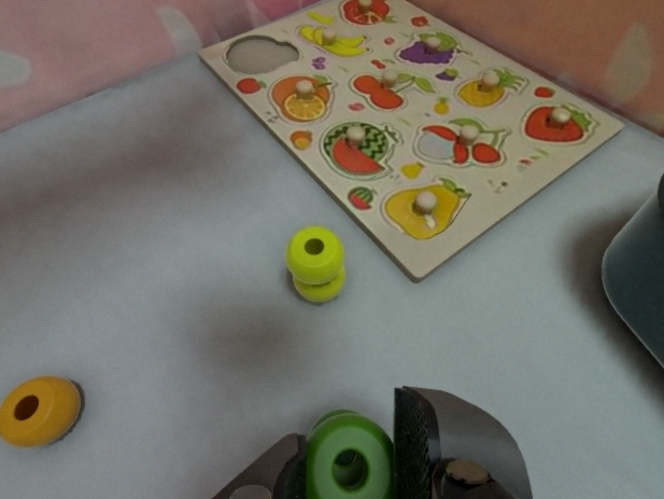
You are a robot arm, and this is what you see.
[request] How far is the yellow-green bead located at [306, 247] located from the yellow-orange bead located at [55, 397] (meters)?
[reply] 0.137 m
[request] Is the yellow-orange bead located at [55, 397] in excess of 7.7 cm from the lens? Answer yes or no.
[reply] yes
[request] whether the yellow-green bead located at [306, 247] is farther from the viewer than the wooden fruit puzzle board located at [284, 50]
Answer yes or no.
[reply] no
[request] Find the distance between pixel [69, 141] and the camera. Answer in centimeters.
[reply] 28.4 cm
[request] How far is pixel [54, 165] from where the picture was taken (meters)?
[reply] 0.271 m
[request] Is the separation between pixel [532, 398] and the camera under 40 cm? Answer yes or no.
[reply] yes
